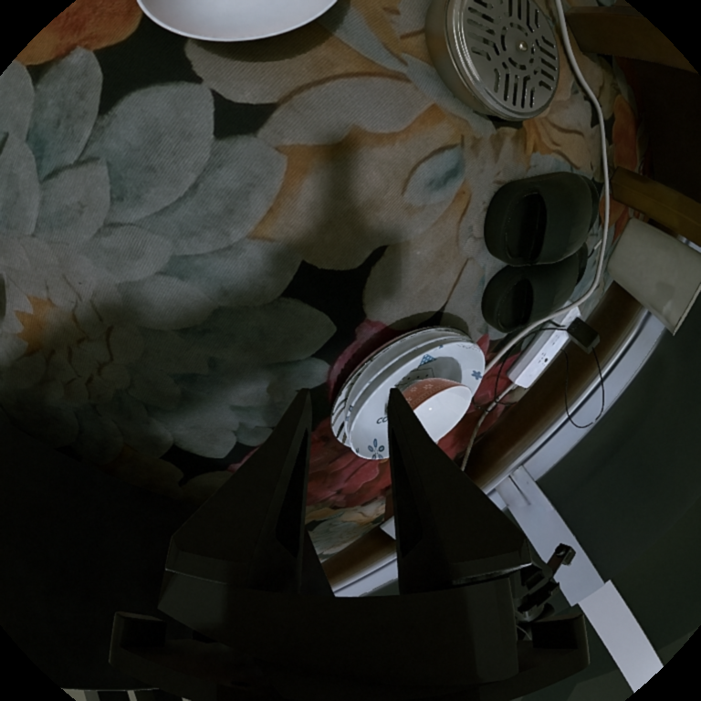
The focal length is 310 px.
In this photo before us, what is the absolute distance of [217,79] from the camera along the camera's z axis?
0.122 m

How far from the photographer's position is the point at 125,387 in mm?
226

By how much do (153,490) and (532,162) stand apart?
61.2 centimetres

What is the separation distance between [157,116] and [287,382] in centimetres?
25.8

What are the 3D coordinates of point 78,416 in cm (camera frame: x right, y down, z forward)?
(-27.2, 6.6, 21.6)

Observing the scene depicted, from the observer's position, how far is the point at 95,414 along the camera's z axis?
0.225 metres

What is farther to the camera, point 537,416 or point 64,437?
point 537,416

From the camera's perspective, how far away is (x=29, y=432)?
0.193m

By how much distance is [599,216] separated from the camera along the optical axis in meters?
0.349

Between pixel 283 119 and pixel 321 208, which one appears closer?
pixel 283 119

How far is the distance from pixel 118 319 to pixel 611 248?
75.0cm

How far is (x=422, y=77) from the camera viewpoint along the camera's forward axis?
16.2cm

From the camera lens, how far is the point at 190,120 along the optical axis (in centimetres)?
13.3

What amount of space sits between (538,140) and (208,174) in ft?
1.051

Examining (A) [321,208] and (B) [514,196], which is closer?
(A) [321,208]

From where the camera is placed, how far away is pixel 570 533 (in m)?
0.470

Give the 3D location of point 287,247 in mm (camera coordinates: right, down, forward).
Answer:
(-47, -77, 218)

